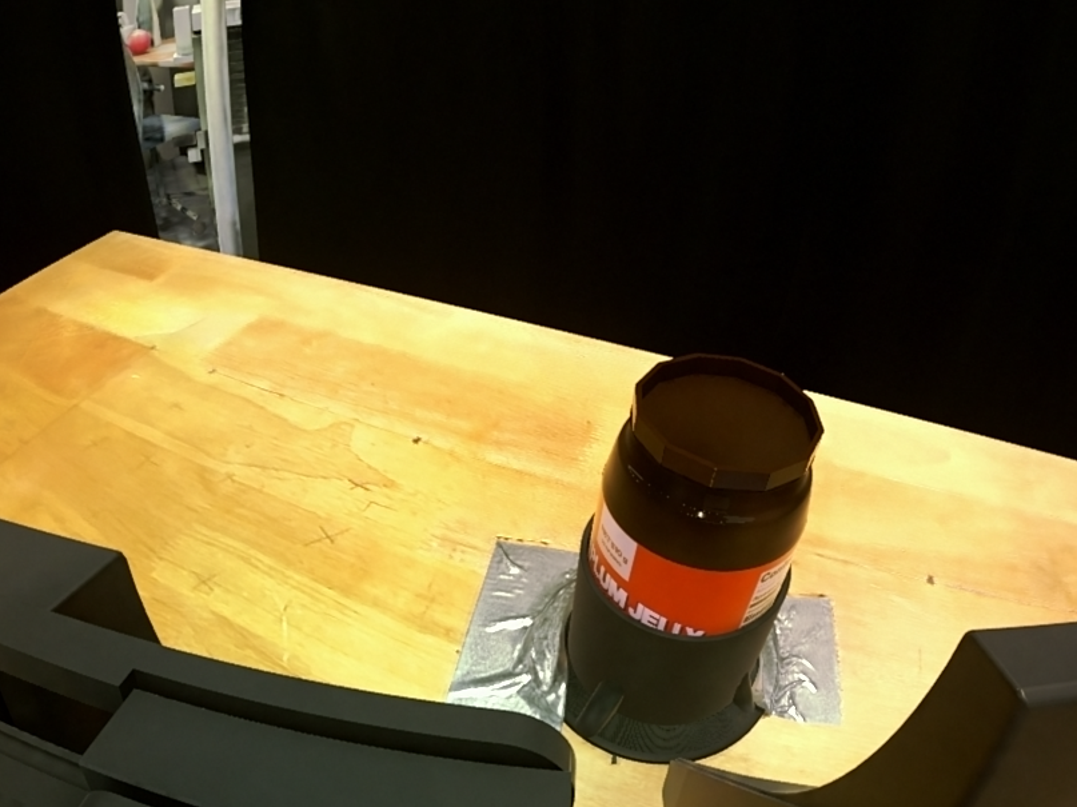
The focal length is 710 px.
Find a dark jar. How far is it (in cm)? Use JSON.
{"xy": [679, 479], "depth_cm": 19.6}
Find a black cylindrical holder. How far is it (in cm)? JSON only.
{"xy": [578, 640], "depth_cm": 25.5}
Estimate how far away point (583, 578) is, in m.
0.24
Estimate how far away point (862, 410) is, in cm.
43.7
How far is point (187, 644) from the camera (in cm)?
27.0
